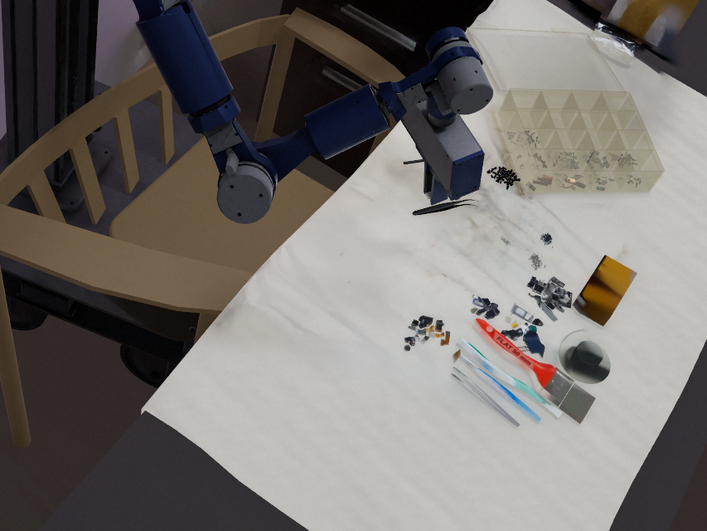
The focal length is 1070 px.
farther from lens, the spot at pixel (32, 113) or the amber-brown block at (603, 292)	the spot at pixel (32, 113)
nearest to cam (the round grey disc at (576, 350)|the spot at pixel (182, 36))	the spot at pixel (182, 36)
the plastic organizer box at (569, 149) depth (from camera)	1.75 m
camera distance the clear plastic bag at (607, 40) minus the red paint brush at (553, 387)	0.48 m
